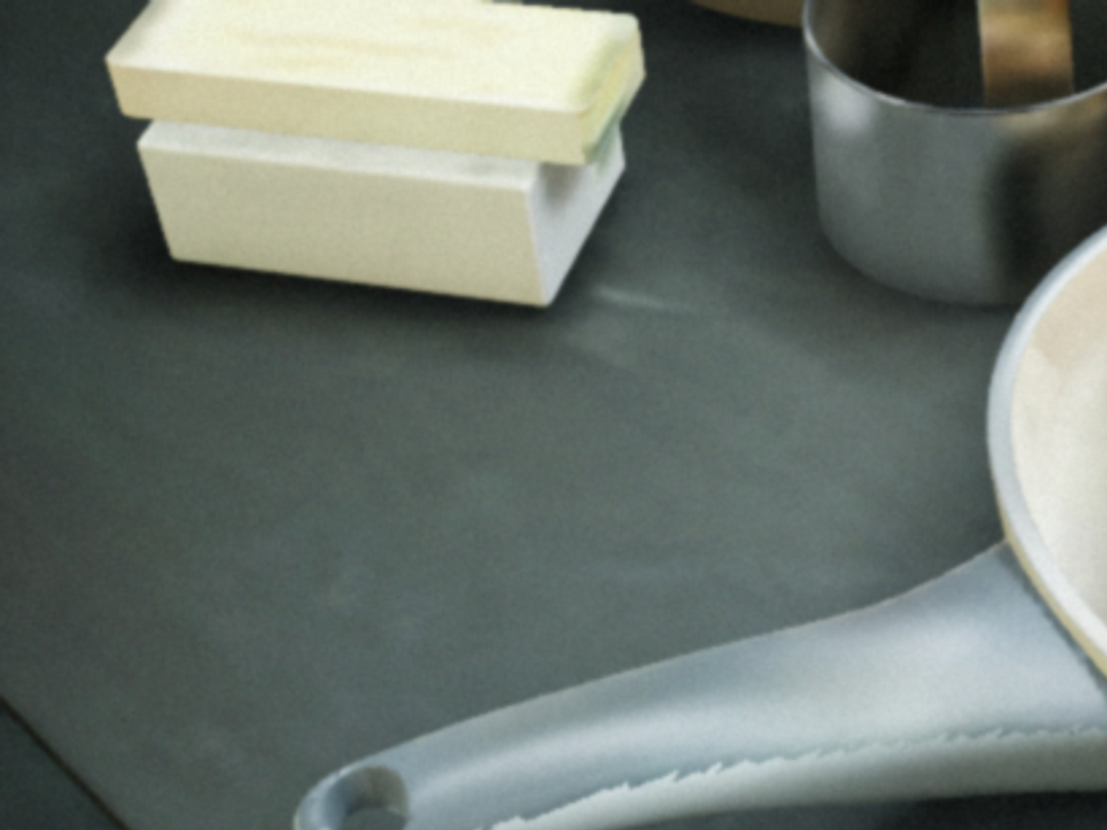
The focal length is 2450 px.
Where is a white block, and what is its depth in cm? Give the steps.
Position in the image: (208, 198)
Edges: (159, 210), (597, 215)
Span in the image = sqrt((597 - 159)**2 + (215 - 210)**2) = 438 px
Real span ~ 6.8 cm
Depth = focal length * real span / span in the image = 2450 * 6.8 / 438 = 38.0 cm
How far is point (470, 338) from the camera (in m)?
0.369
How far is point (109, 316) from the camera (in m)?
0.382
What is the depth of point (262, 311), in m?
0.379
